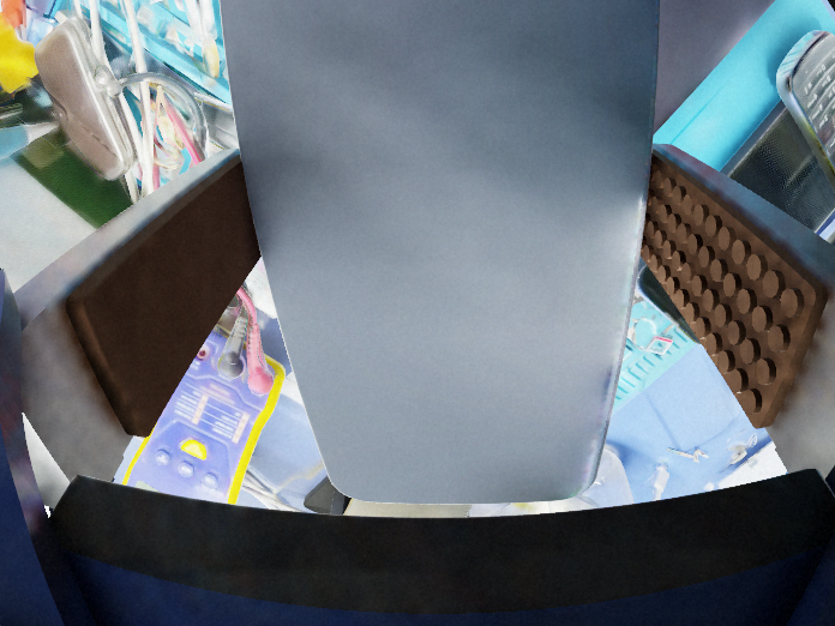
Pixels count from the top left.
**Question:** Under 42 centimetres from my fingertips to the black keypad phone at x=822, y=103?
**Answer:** Yes

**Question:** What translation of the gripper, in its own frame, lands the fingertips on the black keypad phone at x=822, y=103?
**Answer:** 17.4 centimetres right / 1.4 centimetres up / 8.9 centimetres forward

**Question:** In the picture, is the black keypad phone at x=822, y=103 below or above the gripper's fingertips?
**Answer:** Above

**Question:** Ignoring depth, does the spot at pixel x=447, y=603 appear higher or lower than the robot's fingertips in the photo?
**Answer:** Lower

